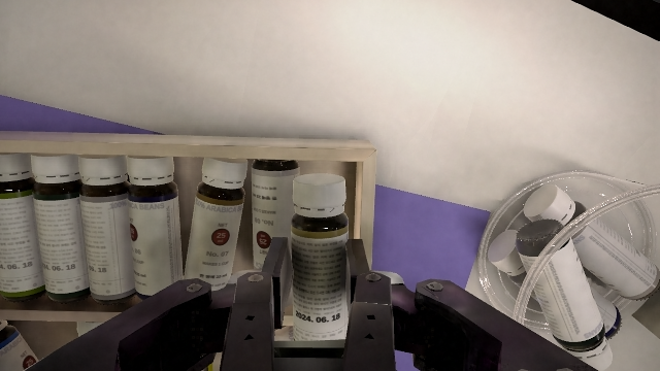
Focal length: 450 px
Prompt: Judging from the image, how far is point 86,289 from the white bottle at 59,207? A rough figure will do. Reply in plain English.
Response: I get 5 centimetres.

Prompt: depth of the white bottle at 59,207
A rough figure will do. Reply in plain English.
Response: 22 centimetres or so.

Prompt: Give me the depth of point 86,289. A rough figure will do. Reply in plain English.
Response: It's roughly 24 centimetres from the lens.

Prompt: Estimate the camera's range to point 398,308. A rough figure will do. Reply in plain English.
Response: The camera is 14 centimetres from point 398,308.

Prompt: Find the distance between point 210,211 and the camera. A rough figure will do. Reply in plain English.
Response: It's 22 centimetres away.

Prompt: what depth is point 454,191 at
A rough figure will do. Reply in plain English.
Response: 24 centimetres or so.

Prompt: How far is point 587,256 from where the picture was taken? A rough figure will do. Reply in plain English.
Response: Around 23 centimetres.

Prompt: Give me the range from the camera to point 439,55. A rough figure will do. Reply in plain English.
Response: Somewhere near 23 centimetres.

